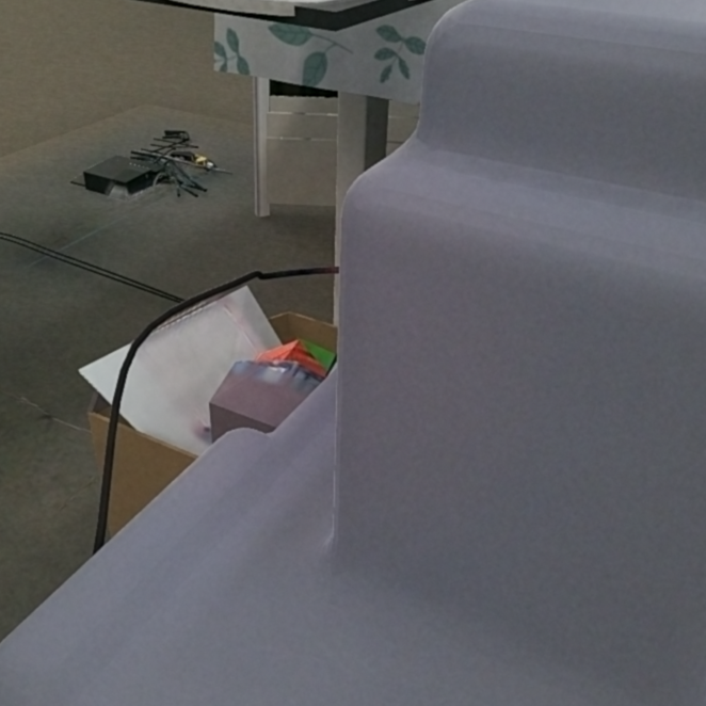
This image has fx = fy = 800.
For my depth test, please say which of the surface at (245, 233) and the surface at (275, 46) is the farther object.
The surface at (245, 233).
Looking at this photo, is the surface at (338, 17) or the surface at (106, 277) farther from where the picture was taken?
The surface at (106, 277).
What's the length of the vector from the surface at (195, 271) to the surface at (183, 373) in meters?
Approximately 0.80 m.
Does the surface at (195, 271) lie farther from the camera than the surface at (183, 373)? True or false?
True.
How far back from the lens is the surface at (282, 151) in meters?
Approximately 1.85 m.
